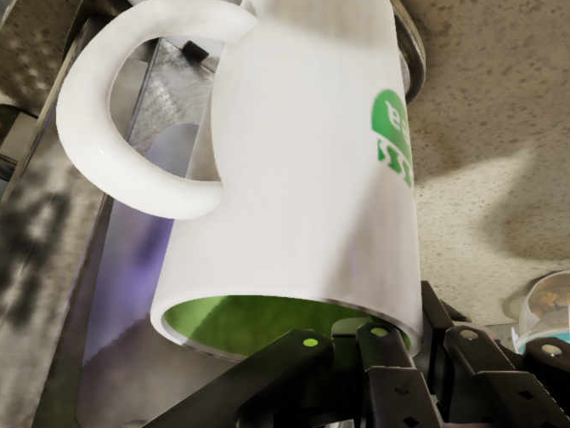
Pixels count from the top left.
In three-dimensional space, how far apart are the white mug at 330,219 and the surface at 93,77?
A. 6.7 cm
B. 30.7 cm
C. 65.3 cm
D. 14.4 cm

A

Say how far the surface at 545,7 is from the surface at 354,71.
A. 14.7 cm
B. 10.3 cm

A

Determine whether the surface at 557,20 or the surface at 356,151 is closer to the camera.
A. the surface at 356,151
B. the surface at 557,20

A

